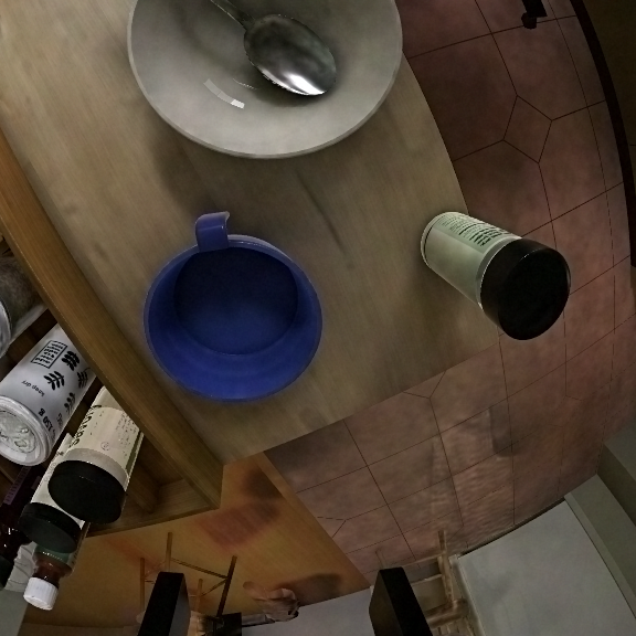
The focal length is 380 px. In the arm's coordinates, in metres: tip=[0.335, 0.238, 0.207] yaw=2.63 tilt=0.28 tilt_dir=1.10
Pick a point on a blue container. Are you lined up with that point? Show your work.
Blue container: pixel (263, 329)
Going straight down, the gripper lands at: (266, 314)
Error right in the image ≈ -0.002 m
Error up in the image ≈ -0.013 m
Image right, in the arm's axes = (cos(yaw), sin(yaw)) = (cos(2.63), sin(2.63)) = (-0.872, 0.490)
Image up, in the arm's axes = (-sin(yaw), cos(yaw)) = (-0.490, -0.872)
Move = error right × image right + error up × image up = -0.002 × (-0.872, 0.490) + (-0.013) × (-0.490, -0.872) = (0.008, 0.010) m
Goal = tip + move = (0.335, 0.238) + (0.008, 0.010) = (0.343, 0.248) m
Distance to move = √(0.008² + 0.010²) = 0.013 m
Lined up (within 0.02 m)? 0.013 < 0.02, so yes
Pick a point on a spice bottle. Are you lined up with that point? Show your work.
Spice bottle: pixel (114, 430)
Going straight down, the gripper lands at: (266, 314)
Error right in the image ≈ -0.103 m
Error up in the image ≈ -0.057 m
Image right, in the arm's axes = (cos(yaw), sin(yaw)) = (cos(2.63), sin(2.63)) = (-0.872, 0.490)
Image up, in the arm's axes = (-sin(yaw), cos(yaw)) = (-0.490, -0.872)
Move = error right × image right + error up × image up = -0.103 × (-0.872, 0.490) + (-0.057) × (-0.490, -0.872) = (0.118, -0.001) m
Goal = tip + move = (0.335, 0.238) + (0.118, -0.001) = (0.453, 0.237) m
Distance to move = √(0.118² + (-0.001)²) = 0.118 m
Lined up (within 0.02 m)? 0.118 ≥ 0.02, so no
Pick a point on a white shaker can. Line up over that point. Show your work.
White shaker can: pixel (51, 392)
Going straight down, the gripper lands at: (266, 314)
Error right in the image ≈ -0.124 m
Error up in the image ≈ -0.009 m
Image right, in the arm's axes = (cos(yaw), sin(yaw)) = (cos(2.63), sin(2.63)) = (-0.872, 0.490)
Image up, in the arm's axes = (-sin(yaw), cos(yaw)) = (-0.490, -0.872)
Move = error right × image right + error up × image up = -0.124 × (-0.872, 0.490) + (-0.009) × (-0.490, -0.872) = (0.113, -0.053) m
Goal = tip + move = (0.335, 0.238) + (0.113, -0.053) = (0.448, 0.185) m
Distance to move = √(0.113² + (-0.053)²) = 0.125 m
Lined up to begin with (within 0.02 m)? 0.125 ≥ 0.02, so no
